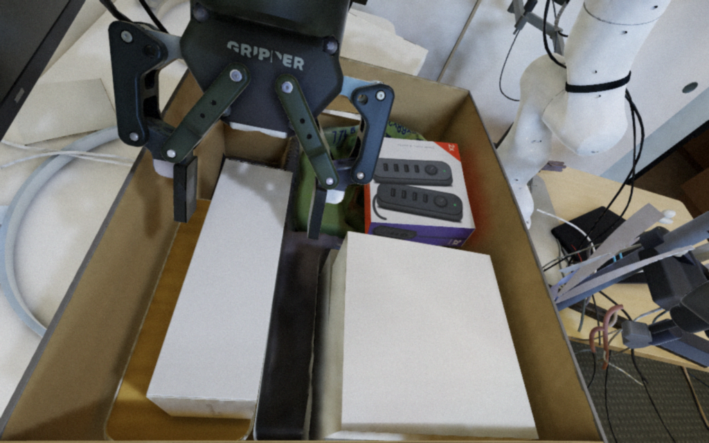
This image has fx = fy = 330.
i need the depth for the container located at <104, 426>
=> It's roughly 21.4 centimetres from the lens.
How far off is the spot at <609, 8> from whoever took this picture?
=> About 49.7 centimetres from the camera.
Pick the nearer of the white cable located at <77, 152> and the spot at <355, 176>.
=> The spot at <355, 176> is the nearer one.
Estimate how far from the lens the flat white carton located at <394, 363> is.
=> Roughly 23.0 centimetres.
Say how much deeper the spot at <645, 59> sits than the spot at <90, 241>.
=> by 99.0 centimetres
